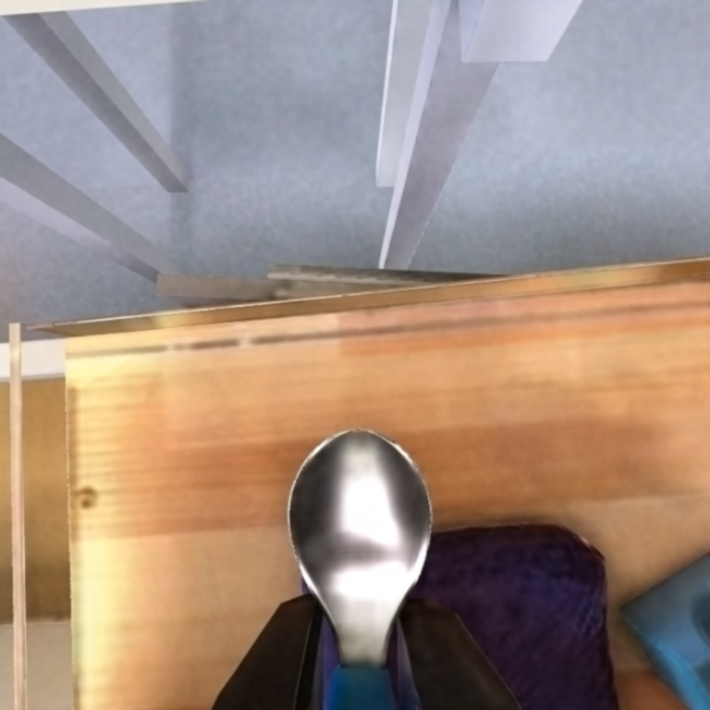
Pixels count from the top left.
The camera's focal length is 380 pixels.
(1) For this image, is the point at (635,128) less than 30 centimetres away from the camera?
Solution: no
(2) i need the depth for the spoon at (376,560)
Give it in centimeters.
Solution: 8.4 centimetres
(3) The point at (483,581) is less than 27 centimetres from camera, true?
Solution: yes
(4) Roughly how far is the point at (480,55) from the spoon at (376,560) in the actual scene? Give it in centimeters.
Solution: 20.8 centimetres
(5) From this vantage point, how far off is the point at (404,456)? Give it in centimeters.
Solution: 8.2 centimetres
